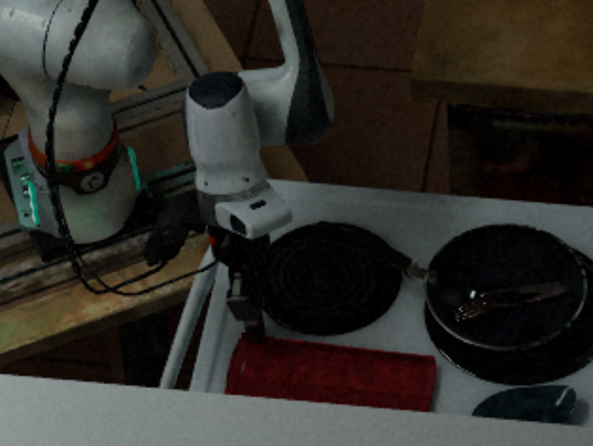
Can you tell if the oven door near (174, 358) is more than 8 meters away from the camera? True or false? false
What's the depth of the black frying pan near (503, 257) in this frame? 4.24 meters or so.
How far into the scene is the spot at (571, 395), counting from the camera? Close to 4.08 meters.
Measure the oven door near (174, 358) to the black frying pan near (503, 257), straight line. About 0.45 meters apart.
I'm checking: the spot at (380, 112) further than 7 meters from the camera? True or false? false
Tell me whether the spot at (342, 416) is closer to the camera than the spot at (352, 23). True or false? true
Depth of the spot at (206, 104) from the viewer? Roughly 3.99 meters.
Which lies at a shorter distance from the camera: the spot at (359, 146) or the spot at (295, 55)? Looks like the spot at (295, 55).
